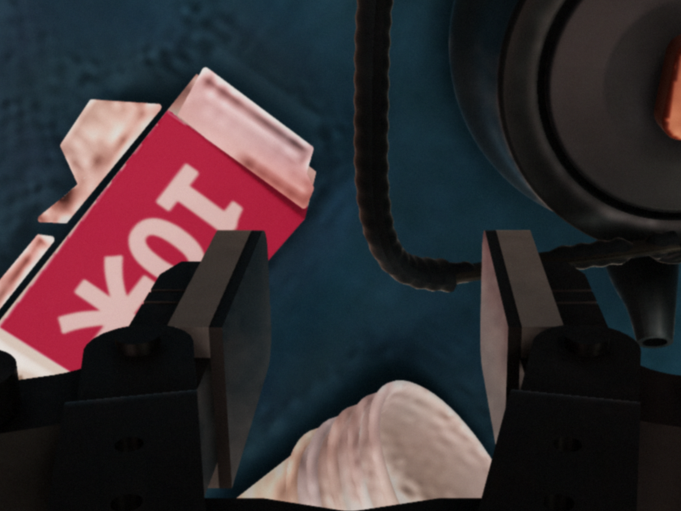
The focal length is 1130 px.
> Does the point at column 384, row 286 appear closer to the camera than the point at column 141, row 503 in this picture?
[a] Yes [b] No
b
> closer one? the point at column 522, row 401 / the point at column 313, row 193
[a] the point at column 522, row 401 [b] the point at column 313, row 193
a
> Estimate how far from the lens the point at column 512, row 182 is.
[a] 0.048 metres [b] 0.282 metres [c] 0.156 metres [d] 0.086 metres
b
> Give me the range from the camera to the point at column 42, row 82.
[a] 0.306 metres [b] 0.178 metres
a
